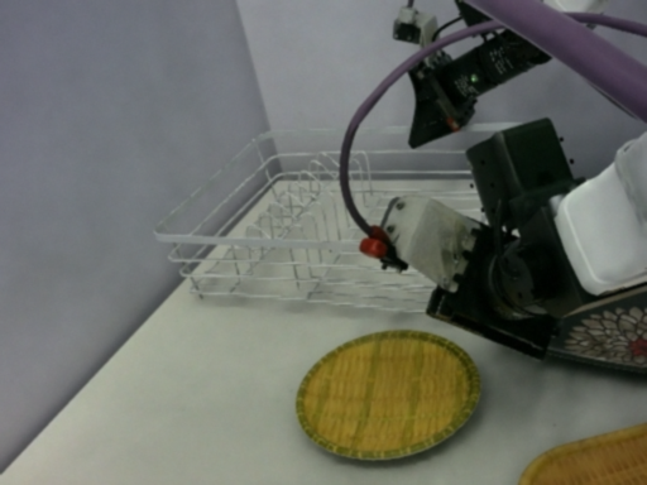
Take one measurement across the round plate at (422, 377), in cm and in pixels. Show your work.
Actual size ≈ 17.9 cm
Edges: (297, 394), (479, 394)
Size in the image = 479 − 297 = 182 px
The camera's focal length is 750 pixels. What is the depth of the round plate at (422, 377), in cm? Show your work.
Distance from the camera = focal length × actual size ÷ size in the image = 750 × 17.9 ÷ 182 = 73.8 cm
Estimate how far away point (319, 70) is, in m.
1.19
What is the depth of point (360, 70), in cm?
116.5
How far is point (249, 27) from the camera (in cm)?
119.7
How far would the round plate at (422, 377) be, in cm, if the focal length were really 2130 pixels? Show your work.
Distance from the camera = focal length × actual size ÷ size in the image = 2130 × 17.9 ÷ 182 = 209.5 cm
